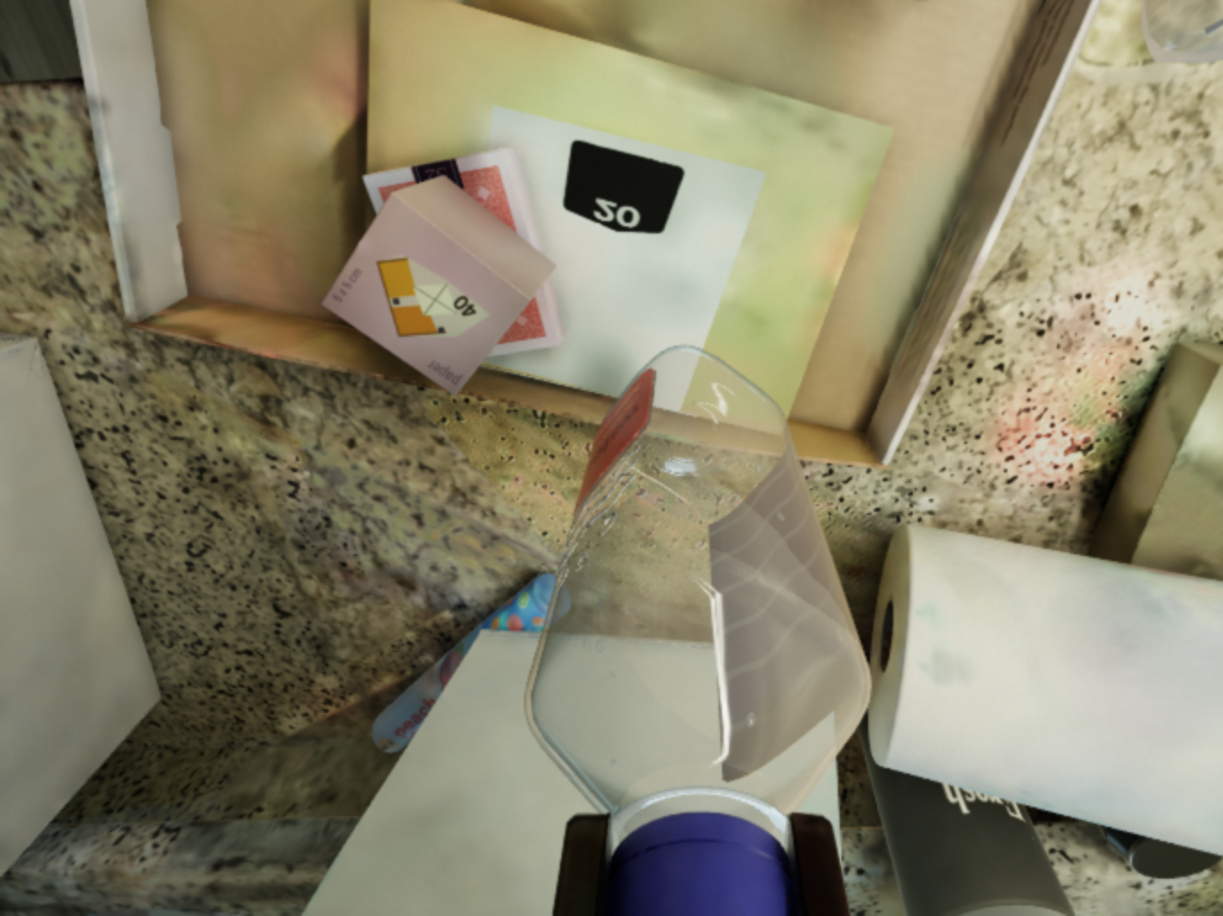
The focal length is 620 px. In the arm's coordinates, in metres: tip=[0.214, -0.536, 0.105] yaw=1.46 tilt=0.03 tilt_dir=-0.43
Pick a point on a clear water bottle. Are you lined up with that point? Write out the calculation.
Clear water bottle: at (690, 651)
Spot straight below the gripper: (694, 423)
Offset right in the image ≈ -0.002 m
Offset up in the image ≈ 0.025 m, ignoring height (the point only appears below the landing spot because of the viewpoint)
Image right, in the arm's axes = (cos(yaw), sin(yaw)) = (cos(1.46), sin(1.46)) = (0.111, 0.994)
Image up, in the arm's axes = (-sin(yaw), cos(yaw)) = (-0.994, 0.111)
Move = offset right × image right + offset up × image up = -0.002 × (0.111, 0.994) + 0.025 × (-0.994, 0.111) = (-0.025, 0.001) m
Target = tip + move = (0.214, -0.536) + (-0.025, 0.001) = (0.189, -0.535) m
Length of the move = √((-0.025)² + 0.001²) = 0.025 m
Lined up (within 0.02 m)? 0.025 ≥ 0.02, so no
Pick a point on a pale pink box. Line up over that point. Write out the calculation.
Pale pink box: at (400, 286)
Spot straight below the gripper: (694, 423)
Offset right in the image ≈ -0.114 m
Offset up in the image ≈ 0.045 m
Image right, in the arm's axes = (cos(yaw), sin(yaw)) = (cos(1.46), sin(1.46)) = (0.111, 0.994)
Image up, in the arm's axes = (-sin(yaw), cos(yaw)) = (-0.994, 0.111)
Move = offset right × image right + offset up × image up = -0.114 × (0.111, 0.994) + 0.045 × (-0.994, 0.111) = (-0.057, -0.108) m
Target = tip + move = (0.214, -0.536) + (-0.057, -0.108) = (0.157, -0.644) m
Length of the move = √((-0.057)² + (-0.108)²) = 0.122 m
Lined up already (within 0.02 m)? 0.122 ≥ 0.02, so no
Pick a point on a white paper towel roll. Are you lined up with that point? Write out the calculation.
White paper towel roll: at (988, 660)
Spot straight below the gripper: (694, 423)
Offset right in the image ≈ 0.140 m
Offset up in the image ≈ -0.128 m
Image right, in the arm's axes = (cos(yaw), sin(yaw)) = (cos(1.46), sin(1.46)) = (0.111, 0.994)
Image up, in the arm's axes = (-sin(yaw), cos(yaw)) = (-0.994, 0.111)
Move = offset right × image right + offset up × image up = 0.140 × (0.111, 0.994) + (-0.128) × (-0.994, 0.111) = (0.143, 0.125) m
Target = tip + move = (0.214, -0.536) + (0.143, 0.125) = (0.357, -0.411) m
Length of the move = √(0.143² + 0.125²) = 0.190 m
Lined up (within 0.02 m)? 0.190 ≥ 0.02, so no
